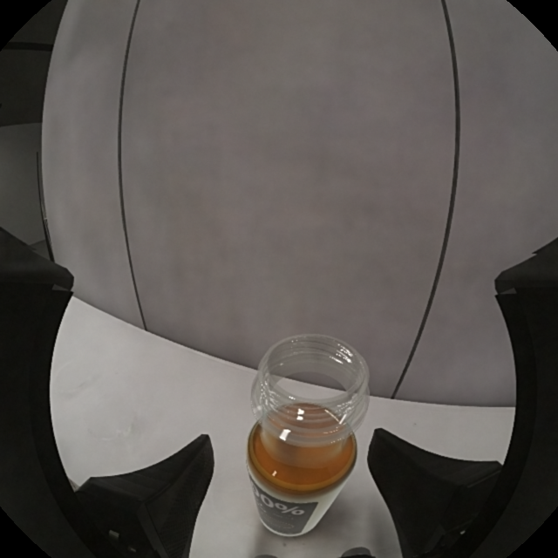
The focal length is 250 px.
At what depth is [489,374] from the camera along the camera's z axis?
0.676 feet

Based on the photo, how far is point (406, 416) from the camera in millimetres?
233

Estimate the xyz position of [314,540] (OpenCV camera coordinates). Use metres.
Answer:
(0.028, 0.209, 0.117)

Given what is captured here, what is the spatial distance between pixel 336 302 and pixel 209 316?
167 millimetres

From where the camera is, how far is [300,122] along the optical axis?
0.618 ft

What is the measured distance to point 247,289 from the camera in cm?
27.5

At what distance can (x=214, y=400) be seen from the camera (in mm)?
266

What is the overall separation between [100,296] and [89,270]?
0.06 m

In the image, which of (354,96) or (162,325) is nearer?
(354,96)

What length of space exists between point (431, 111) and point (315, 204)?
5.35 inches

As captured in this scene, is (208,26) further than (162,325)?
No

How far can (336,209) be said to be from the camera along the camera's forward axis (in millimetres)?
208

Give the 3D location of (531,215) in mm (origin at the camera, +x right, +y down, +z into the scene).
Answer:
(233, -58, 138)

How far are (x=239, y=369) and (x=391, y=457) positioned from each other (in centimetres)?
26.7

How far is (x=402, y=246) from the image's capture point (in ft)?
0.65

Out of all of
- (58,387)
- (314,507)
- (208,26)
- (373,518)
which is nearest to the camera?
(314,507)

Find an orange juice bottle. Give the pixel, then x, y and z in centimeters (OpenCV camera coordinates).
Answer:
[292, 381], at (0.6, 4.3, 9.7)

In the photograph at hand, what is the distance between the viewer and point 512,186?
138 mm
